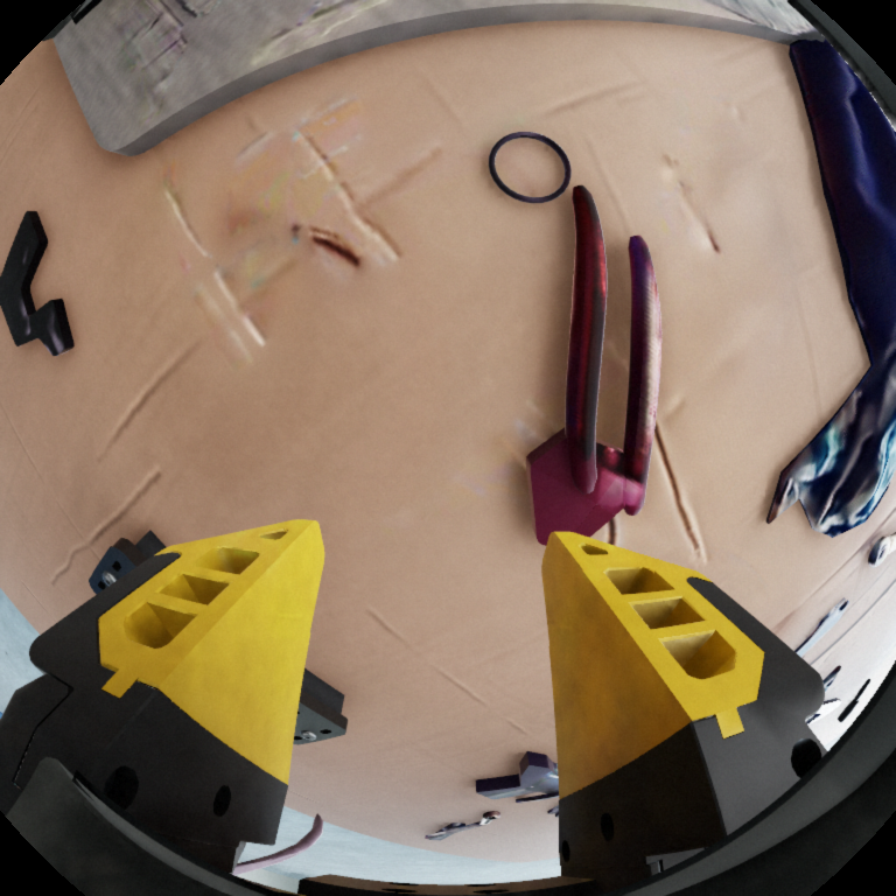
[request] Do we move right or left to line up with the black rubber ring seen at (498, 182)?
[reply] right
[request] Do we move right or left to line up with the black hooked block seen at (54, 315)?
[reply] left
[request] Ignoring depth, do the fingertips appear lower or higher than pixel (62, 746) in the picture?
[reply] higher
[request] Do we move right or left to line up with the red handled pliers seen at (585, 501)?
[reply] right
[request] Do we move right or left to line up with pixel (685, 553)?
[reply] right
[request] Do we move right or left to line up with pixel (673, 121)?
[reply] right
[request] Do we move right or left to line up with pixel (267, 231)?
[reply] left
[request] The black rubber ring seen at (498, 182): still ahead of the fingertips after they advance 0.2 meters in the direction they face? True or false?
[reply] false
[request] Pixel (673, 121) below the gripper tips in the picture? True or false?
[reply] false
